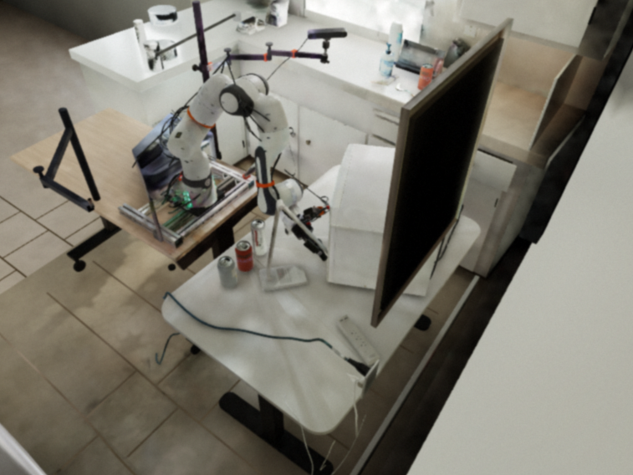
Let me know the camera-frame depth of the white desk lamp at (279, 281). 184 centimetres
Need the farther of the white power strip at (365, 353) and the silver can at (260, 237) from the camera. the silver can
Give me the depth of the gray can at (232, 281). 180 centimetres
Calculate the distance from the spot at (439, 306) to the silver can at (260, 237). 131 centimetres
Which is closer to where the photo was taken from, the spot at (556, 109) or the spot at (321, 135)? the spot at (556, 109)
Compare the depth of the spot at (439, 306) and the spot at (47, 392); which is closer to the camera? the spot at (47, 392)
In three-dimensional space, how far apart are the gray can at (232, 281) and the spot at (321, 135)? 149 centimetres
